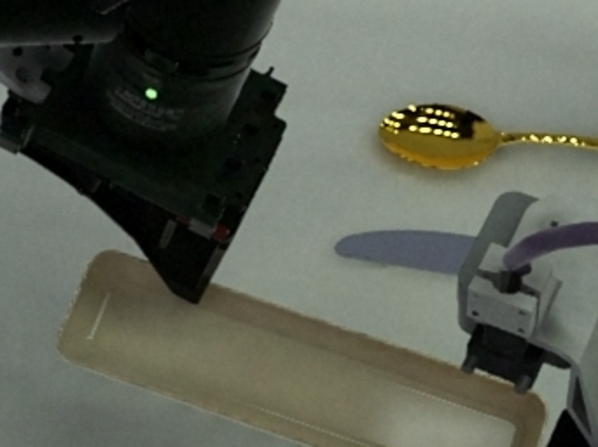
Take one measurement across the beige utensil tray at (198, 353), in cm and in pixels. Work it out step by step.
Physical size ≈ 5.1 cm
Edges: (283, 437), (324, 319)
Size in pixels = √((324 − 283)² + (437 − 319)²) = 125 px
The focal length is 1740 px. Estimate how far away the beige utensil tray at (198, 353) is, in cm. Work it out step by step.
Distance = focal length × physical size / size in pixels = 1740 × 5.1 / 125 = 71.0 cm
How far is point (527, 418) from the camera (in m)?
0.718
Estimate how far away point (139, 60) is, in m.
0.620
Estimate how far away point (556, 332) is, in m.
0.504
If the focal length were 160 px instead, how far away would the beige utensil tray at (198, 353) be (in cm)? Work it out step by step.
Distance = focal length × physical size / size in pixels = 160 × 5.1 / 125 = 6.5 cm
